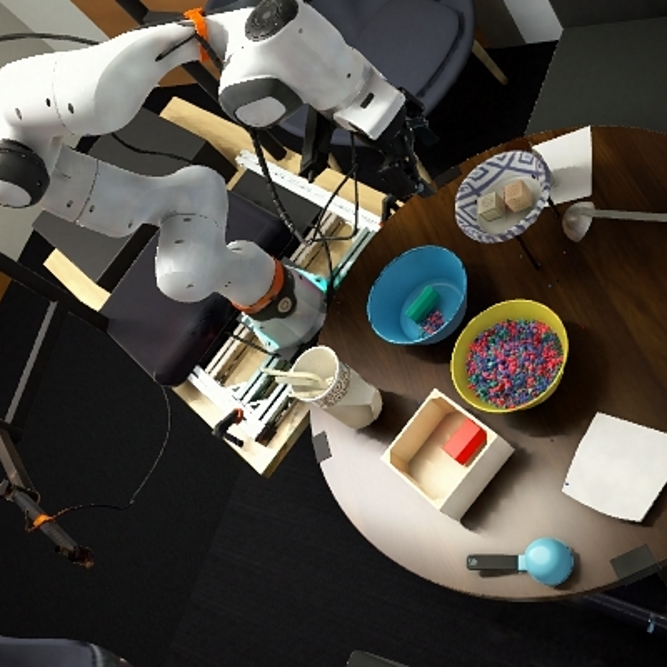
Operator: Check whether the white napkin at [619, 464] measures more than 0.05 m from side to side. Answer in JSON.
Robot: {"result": true}
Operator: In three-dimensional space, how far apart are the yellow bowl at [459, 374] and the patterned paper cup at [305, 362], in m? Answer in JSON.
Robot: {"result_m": 0.24}
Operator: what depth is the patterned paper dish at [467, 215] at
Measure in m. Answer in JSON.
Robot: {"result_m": 1.29}
